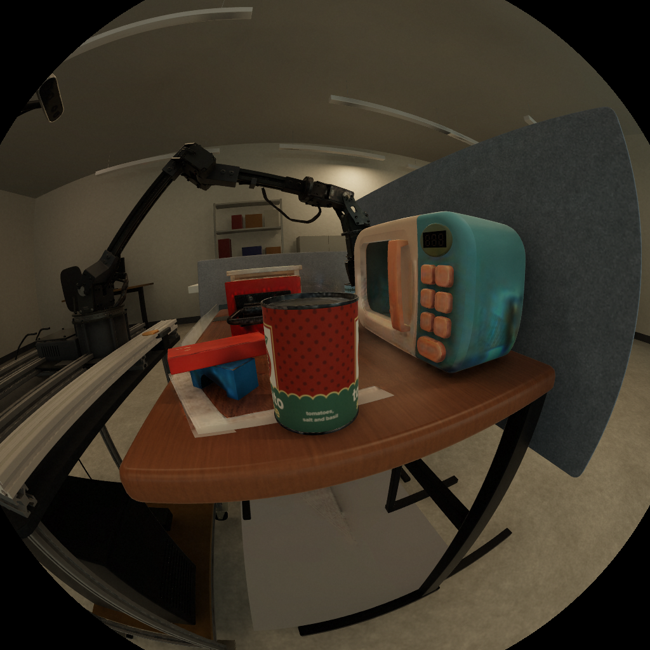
camera depth of the surface at (182, 408) - 17.6 cm
the red block at (203, 351) ↔ the blue block at (236, 378) distance - 3.4 cm
estimated depth of the surface at (317, 433) - 14.9 cm
measured depth of the blue block at (236, 378) - 19.0 cm
the red block at (203, 351) depth estimate - 18.7 cm
the surface at (456, 288) depth estimate - 18.6 cm
distance between the surface at (518, 149) and the surface at (456, 288) - 21.7 cm
closer to camera (the surface at (197, 453) vs the surface at (518, 149)) - the surface at (197, 453)
